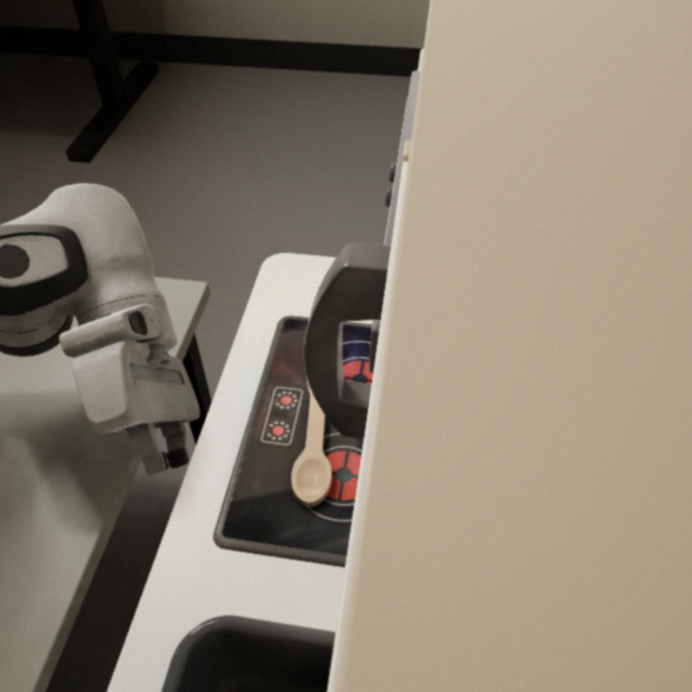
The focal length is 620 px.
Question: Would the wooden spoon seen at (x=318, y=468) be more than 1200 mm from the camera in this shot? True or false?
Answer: false

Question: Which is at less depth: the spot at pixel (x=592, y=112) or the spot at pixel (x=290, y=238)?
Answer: the spot at pixel (x=592, y=112)

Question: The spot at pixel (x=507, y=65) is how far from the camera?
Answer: about 206 mm

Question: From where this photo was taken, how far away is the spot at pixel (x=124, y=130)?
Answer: about 2072 mm

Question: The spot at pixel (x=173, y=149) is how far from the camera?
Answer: about 1994 mm

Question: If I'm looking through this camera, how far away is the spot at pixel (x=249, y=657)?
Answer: about 477 mm

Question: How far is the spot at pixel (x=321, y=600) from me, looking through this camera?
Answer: about 480 mm

